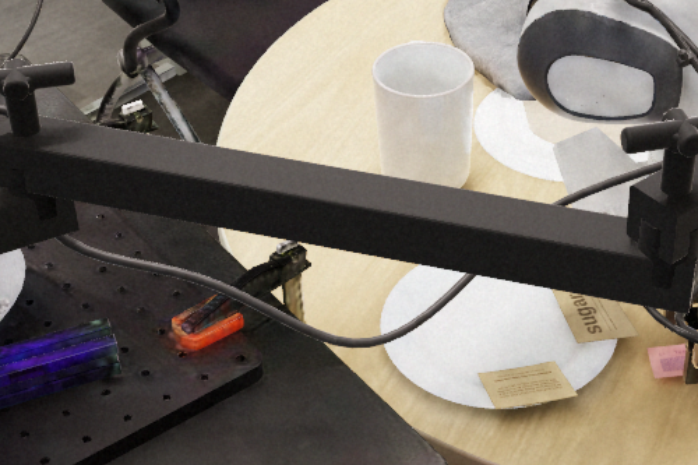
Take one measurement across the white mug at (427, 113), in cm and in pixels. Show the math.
True span ≈ 8.4 cm
Endpoints: (375, 112), (471, 115)
Apparent span = √((471 − 375)² + (115 − 112)²) = 96 px
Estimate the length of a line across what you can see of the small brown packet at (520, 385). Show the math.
True span ≈ 6.2 cm
Endpoints: (485, 392), (566, 378)
Apparent span = √((566 − 485)² + (392 − 378)²) = 82 px
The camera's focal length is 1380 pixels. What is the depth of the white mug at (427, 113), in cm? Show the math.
Depth = focal length × true span / apparent span = 1380 × 8.4 / 96 = 120.8 cm
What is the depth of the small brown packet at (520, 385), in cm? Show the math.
Depth = focal length × true span / apparent span = 1380 × 6.2 / 82 = 104.3 cm
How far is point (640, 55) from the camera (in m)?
0.87
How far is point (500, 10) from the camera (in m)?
1.45
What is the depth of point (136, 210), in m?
0.49
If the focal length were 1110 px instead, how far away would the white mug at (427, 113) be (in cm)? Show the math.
Depth = focal length × true span / apparent span = 1110 × 8.4 / 96 = 97.1 cm
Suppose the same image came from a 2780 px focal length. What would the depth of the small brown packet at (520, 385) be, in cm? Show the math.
Depth = focal length × true span / apparent span = 2780 × 6.2 / 82 = 210.2 cm
